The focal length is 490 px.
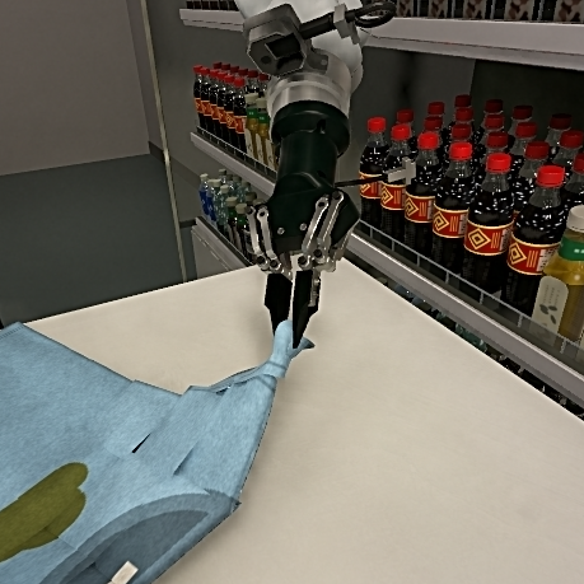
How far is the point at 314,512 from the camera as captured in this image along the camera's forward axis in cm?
37.0

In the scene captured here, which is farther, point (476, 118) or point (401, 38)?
point (476, 118)

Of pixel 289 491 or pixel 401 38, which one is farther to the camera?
pixel 401 38

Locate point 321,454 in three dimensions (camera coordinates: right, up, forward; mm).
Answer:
(25, -143, 420)

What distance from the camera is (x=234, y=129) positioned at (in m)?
1.487

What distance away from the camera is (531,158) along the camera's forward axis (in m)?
0.710

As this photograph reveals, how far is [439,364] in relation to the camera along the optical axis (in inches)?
20.82

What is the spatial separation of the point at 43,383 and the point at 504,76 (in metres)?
1.011

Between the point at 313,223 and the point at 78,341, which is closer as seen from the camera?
the point at 313,223

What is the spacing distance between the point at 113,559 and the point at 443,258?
0.662m

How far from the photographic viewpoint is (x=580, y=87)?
0.898 metres

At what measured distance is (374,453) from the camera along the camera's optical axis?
1.382 ft

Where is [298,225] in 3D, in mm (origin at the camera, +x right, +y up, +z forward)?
(5, 51, 392)

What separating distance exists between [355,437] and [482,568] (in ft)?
0.476

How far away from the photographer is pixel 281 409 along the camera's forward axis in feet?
1.546

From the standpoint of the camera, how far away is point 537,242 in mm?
649

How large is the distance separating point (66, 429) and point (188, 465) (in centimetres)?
15.9
